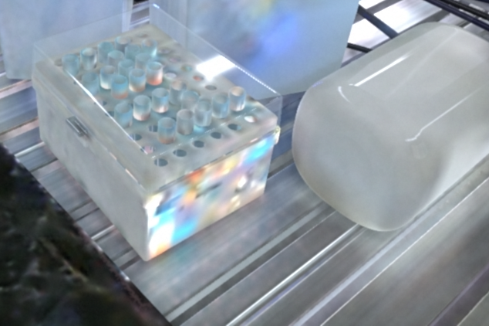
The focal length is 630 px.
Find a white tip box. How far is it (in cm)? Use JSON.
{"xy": [210, 119], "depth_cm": 29.3}
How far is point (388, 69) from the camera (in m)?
0.320
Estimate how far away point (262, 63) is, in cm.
40.4
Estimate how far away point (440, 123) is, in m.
0.296
